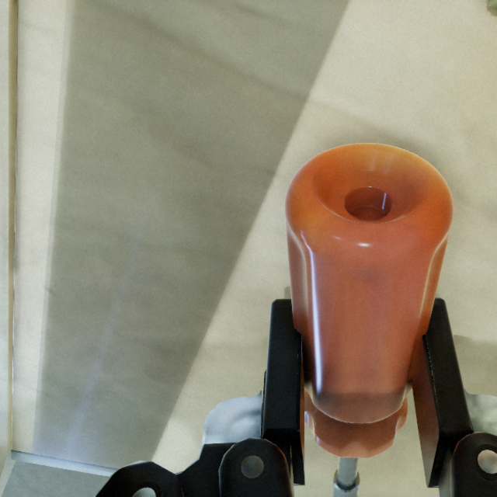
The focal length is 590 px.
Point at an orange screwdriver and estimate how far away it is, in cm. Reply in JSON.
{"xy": [356, 312], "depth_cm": 10.7}
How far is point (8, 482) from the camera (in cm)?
34.2
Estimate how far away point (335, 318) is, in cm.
10.8
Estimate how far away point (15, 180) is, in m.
0.133
